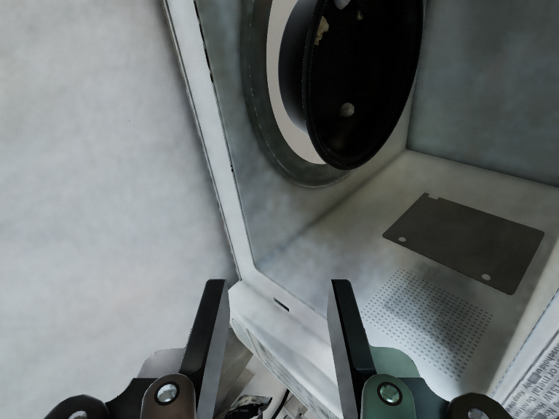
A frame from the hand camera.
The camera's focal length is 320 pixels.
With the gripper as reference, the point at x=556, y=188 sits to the right.
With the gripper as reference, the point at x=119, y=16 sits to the left.
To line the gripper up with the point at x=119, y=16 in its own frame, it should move 110 millimeters left and 96 millimeters up.
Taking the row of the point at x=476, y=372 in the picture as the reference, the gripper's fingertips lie above it.
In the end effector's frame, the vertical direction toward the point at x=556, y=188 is down.
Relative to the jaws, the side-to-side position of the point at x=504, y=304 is 198 millimeters right.
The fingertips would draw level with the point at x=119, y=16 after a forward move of 168 millimeters.
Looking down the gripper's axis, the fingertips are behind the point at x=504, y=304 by 110 millimeters.
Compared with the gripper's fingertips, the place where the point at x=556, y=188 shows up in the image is higher.
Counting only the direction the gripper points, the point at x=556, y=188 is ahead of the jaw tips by 268 millimeters.
